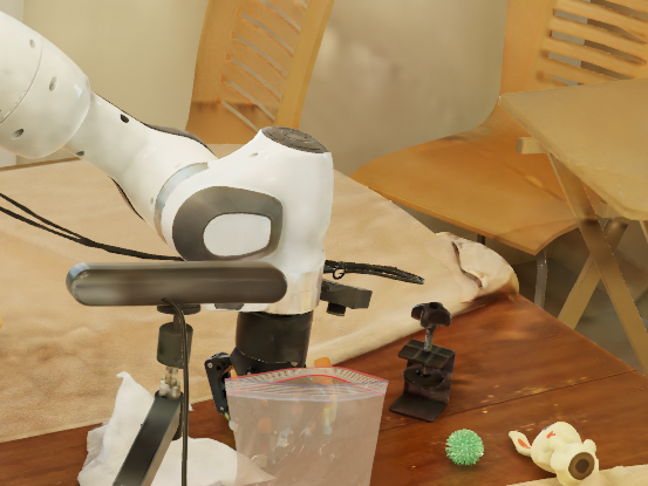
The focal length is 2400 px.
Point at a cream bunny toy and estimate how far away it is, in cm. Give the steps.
Location: (552, 444)
Opposite edges: (541, 467), (574, 428)
Apparent size = √((574 - 541)² + (467 - 428)²) = 51 px
Physical size ≈ 5.4 cm
Depth = focal length × physical size / apparent size = 2400 × 5.4 / 51 = 254.1 cm
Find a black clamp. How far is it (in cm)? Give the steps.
Location: (429, 396)
Opposite edges: (416, 419), (435, 302)
Apparent size = √((435 - 416)² + (419 - 302)²) = 119 px
Physical size ≈ 13.2 cm
Depth = focal length × physical size / apparent size = 2400 × 13.2 / 119 = 266.2 cm
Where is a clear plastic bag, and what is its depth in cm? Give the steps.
Location: (285, 417)
Opposite edges: (233, 433), (377, 437)
Apparent size = √((377 - 233)² + (437 - 433)²) = 144 px
Physical size ≈ 14.3 cm
Depth = focal length × physical size / apparent size = 2400 × 14.3 / 144 = 238.3 cm
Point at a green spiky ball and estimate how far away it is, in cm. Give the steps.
Location: (465, 453)
Opposite edges: (448, 458), (479, 438)
Apparent size = √((479 - 448)² + (458 - 438)²) = 37 px
Physical size ≈ 4.0 cm
Depth = focal length × physical size / apparent size = 2400 × 4.0 / 37 = 259.5 cm
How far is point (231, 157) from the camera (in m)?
2.337
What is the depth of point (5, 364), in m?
2.617
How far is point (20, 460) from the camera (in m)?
2.444
